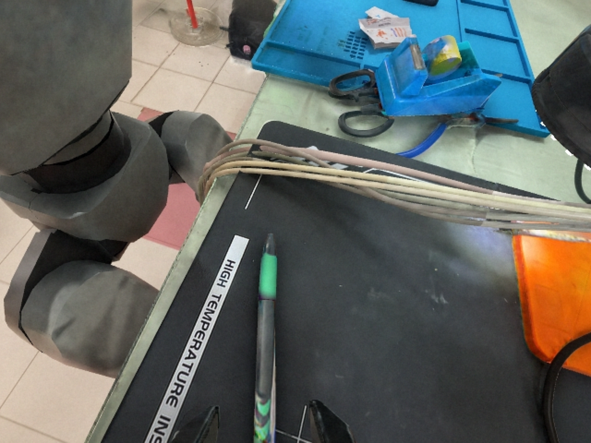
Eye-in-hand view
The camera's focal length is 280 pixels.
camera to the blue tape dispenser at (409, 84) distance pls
Looks like 0.228 metres.
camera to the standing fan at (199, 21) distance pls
Looks like 1.510 metres.
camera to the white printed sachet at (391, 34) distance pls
Looks like 0.327 metres.
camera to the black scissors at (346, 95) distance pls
Looks like 0.270 metres.
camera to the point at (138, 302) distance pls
Looks like 0.265 metres.
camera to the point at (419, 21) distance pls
Looks like 0.372 metres.
